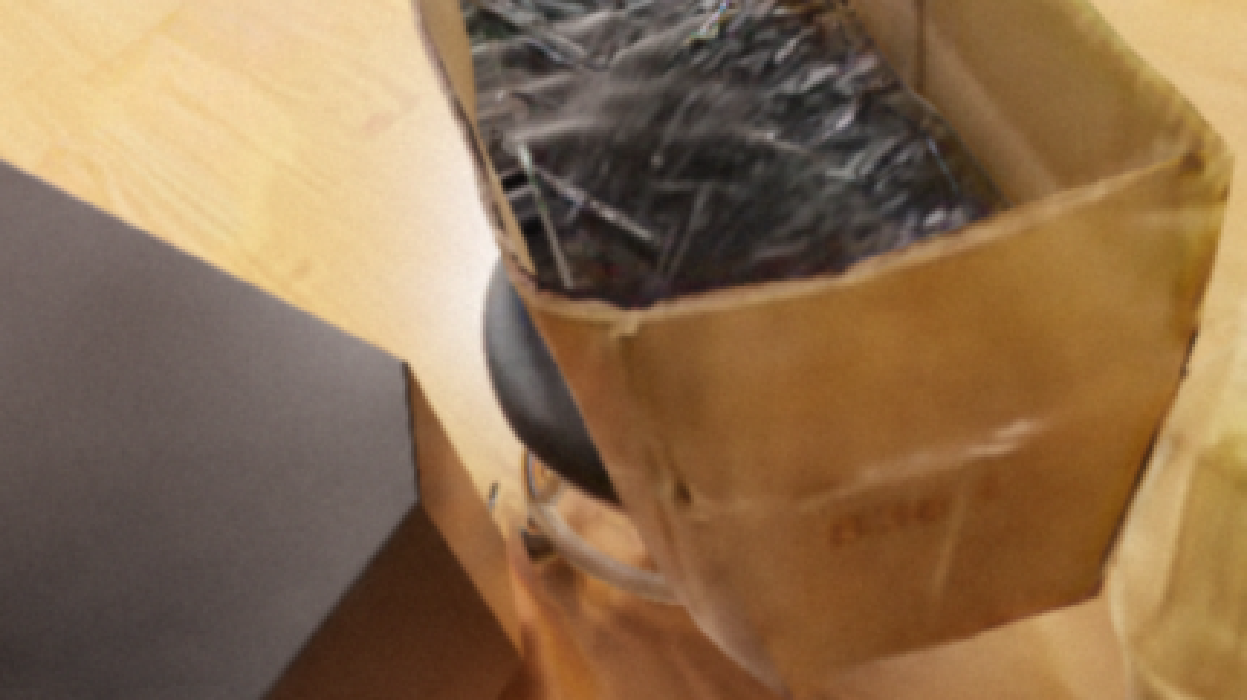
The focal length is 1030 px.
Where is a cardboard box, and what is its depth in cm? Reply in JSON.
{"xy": [993, 426], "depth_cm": 32.7}
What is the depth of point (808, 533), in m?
0.358
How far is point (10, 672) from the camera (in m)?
0.486
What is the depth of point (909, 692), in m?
0.622
